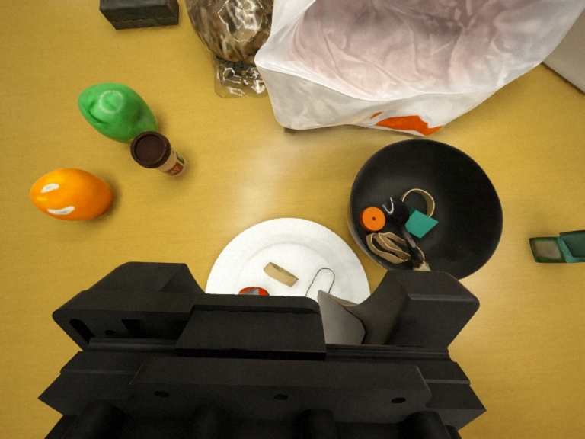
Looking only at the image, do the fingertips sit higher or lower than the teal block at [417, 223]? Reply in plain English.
The fingertips are lower in the image.

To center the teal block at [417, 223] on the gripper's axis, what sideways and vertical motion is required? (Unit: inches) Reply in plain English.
The in-plane displacement from the gripper axis to the teal block at [417, 223] amounts to 6.9 in to the right and 0.7 in up.

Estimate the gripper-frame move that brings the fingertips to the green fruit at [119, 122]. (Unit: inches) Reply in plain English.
About 9.3 in to the left, 5.5 in up and 6.4 in forward.

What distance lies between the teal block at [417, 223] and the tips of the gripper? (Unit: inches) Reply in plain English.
About 7.9 in straight-line.

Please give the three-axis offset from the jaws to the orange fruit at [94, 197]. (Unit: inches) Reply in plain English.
The orange fruit at [94, 197] is 11.1 in to the left, 1.7 in up and 4.9 in forward.

